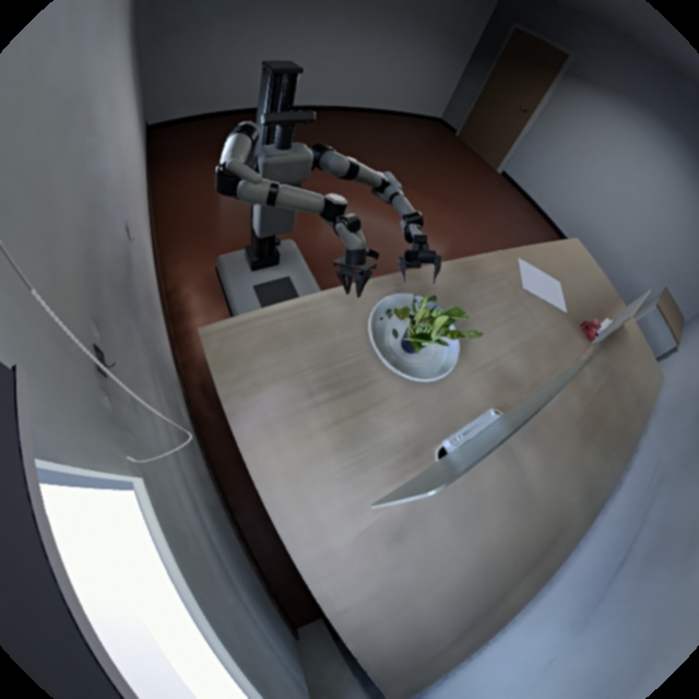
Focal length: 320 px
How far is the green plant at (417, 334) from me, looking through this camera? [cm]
74.7 cm.
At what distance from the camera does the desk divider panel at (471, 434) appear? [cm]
83.0 cm.
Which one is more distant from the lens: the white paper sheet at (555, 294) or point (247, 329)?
The white paper sheet at (555, 294).
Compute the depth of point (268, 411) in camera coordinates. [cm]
75.6 cm.
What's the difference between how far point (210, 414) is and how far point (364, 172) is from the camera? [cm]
32.4 cm.
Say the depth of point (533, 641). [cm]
48.8 cm.
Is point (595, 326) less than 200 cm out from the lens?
Yes.
